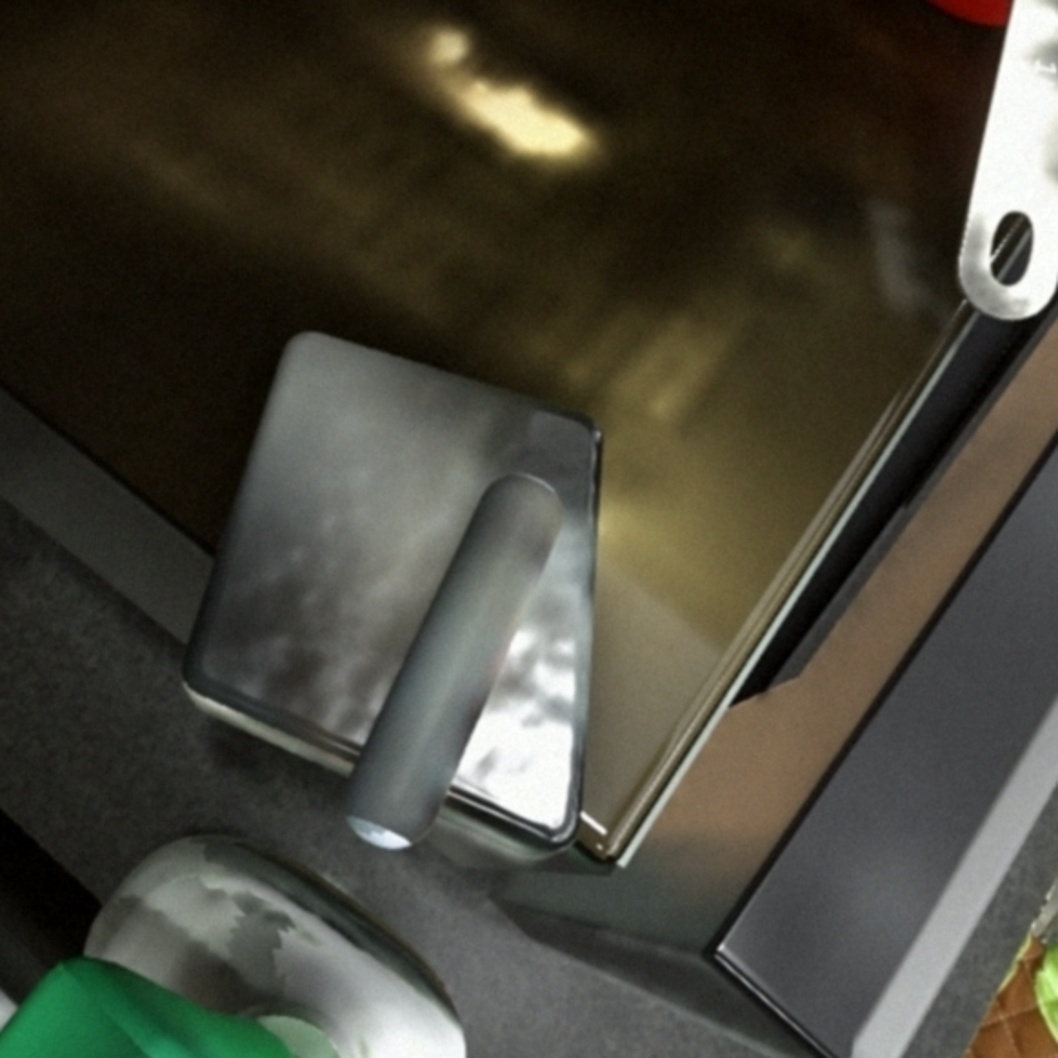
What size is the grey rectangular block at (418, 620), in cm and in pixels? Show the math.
True span ~ 5.9 cm
Opposite edges: (354, 832), (490, 383)
Span in the image = sqrt((490 - 354)**2 + (832 - 383)**2) = 469 px
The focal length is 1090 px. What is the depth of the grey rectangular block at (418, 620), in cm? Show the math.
Distance from the camera = focal length * true span / span in the image = 1090 * 5.9 / 469 = 13.7 cm
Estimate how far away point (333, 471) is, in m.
0.141
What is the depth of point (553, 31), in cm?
19.4
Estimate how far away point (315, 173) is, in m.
0.174
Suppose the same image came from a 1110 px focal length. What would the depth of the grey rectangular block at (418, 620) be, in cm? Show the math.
Distance from the camera = focal length * true span / span in the image = 1110 * 5.9 / 469 = 14.0 cm
